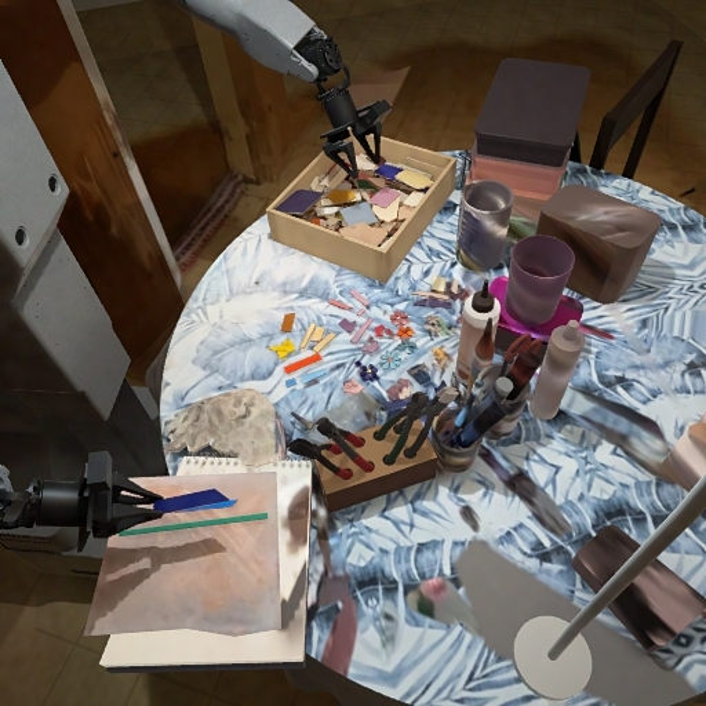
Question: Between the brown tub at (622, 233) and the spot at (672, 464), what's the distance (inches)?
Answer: ~16.1 inches

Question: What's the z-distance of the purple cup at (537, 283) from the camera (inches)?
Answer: ~38.4 inches

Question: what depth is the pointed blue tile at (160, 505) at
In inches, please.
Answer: ~33.6 inches

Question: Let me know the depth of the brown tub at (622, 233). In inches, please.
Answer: ~42.9 inches

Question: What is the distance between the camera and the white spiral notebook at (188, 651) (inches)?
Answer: ~32.4 inches

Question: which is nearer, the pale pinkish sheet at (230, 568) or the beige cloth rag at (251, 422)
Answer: the pale pinkish sheet

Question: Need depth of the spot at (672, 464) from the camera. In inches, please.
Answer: ~37.3 inches

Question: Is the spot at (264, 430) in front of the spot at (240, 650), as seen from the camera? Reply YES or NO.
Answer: NO

